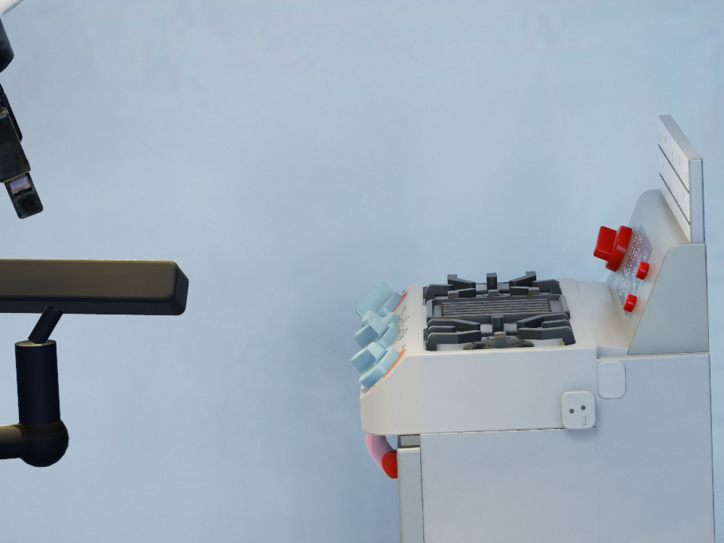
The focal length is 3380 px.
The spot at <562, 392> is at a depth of 2.71 m.
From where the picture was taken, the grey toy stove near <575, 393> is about 2.70 m away.
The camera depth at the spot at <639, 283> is 2.80 m.
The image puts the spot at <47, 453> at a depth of 2.26 m.
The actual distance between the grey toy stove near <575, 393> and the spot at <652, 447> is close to 0.08 m.
